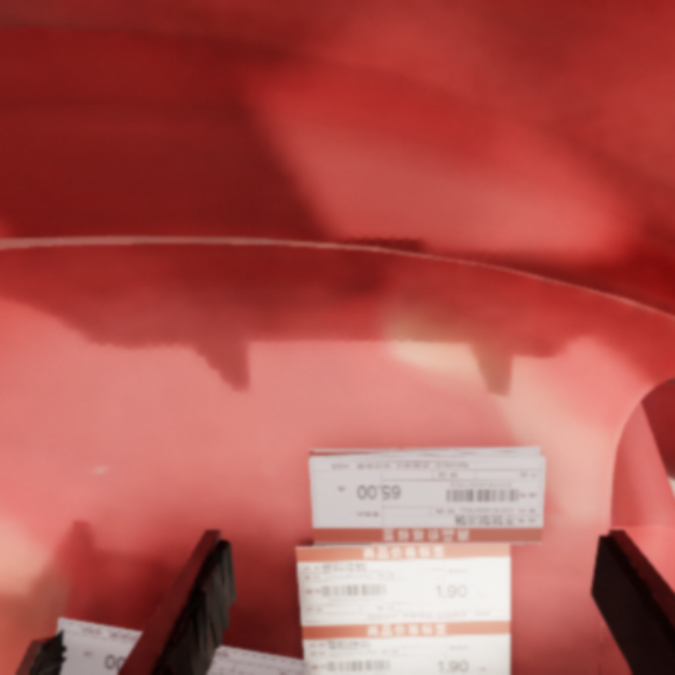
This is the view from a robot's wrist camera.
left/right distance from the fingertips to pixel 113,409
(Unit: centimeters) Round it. 12 centimeters to the left, more or less.
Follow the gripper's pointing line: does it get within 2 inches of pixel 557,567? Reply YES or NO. NO
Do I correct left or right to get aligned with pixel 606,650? Right, no doubt.
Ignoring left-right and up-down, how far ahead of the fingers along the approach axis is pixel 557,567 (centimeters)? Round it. 7 centimeters forward.
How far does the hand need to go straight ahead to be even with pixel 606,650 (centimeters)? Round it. Approx. 6 centimeters.
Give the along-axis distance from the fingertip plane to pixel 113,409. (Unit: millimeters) I'd say 77 millimeters.
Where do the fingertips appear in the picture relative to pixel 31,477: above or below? In the picture, the fingertips are below pixel 31,477.
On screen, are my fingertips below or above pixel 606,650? The fingertips appear above pixel 606,650 in the picture.
